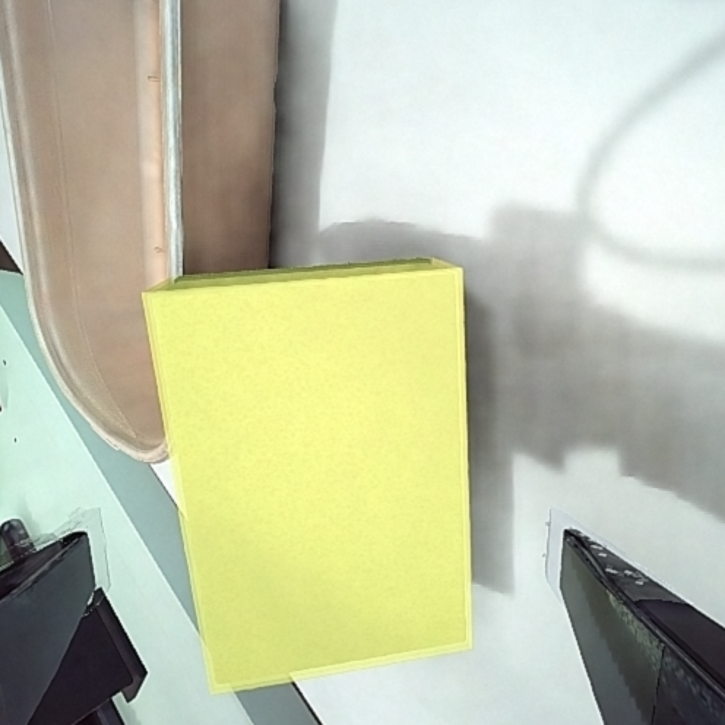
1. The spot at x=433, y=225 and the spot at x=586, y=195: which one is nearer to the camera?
the spot at x=586, y=195
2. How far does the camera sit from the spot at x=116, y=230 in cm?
approximately 21.7 centimeters
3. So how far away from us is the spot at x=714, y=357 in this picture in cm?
approximately 10.5 centimeters
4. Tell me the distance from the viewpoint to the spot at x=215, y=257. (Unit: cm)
approximately 15.4 centimeters
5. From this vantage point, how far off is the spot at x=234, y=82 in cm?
approximately 13.8 centimeters
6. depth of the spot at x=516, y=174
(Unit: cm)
approximately 12.0 centimeters
